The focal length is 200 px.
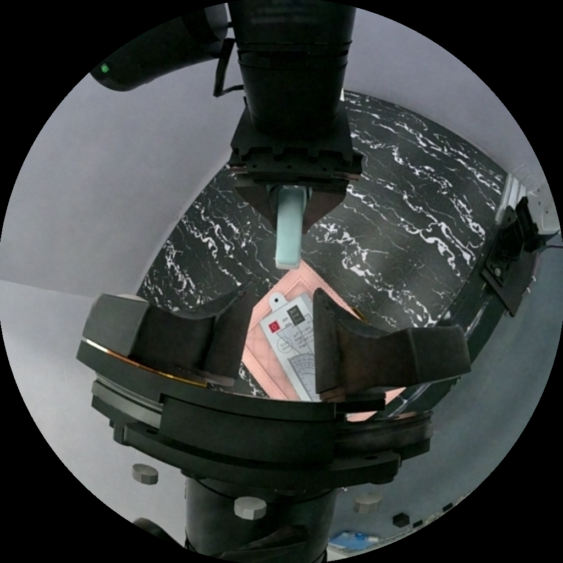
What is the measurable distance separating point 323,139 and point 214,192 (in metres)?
0.524

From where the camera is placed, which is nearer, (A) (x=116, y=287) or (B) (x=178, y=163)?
(B) (x=178, y=163)

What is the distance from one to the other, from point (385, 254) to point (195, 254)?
0.469 meters

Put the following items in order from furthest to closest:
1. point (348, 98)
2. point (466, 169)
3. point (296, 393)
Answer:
point (348, 98)
point (466, 169)
point (296, 393)

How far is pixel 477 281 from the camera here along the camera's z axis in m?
0.245

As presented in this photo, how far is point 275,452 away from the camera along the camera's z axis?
2.2cm

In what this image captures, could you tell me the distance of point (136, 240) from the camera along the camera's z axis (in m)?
0.506

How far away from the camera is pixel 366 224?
0.348m

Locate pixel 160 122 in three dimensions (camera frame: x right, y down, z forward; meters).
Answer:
(-0.317, -0.418, 0.323)

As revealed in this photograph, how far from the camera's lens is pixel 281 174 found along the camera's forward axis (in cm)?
9.9

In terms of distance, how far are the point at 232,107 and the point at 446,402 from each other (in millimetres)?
927

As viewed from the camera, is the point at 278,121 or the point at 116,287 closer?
the point at 278,121

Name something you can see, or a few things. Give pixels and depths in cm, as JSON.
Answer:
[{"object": "mini stapler", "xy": [293, 232], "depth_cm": 15.4}]

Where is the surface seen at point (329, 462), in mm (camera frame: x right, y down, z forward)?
(7, 28, 20)

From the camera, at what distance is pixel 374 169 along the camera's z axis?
35.7cm

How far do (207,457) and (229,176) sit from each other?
0.618m

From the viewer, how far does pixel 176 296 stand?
510mm

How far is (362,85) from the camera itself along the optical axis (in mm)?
383
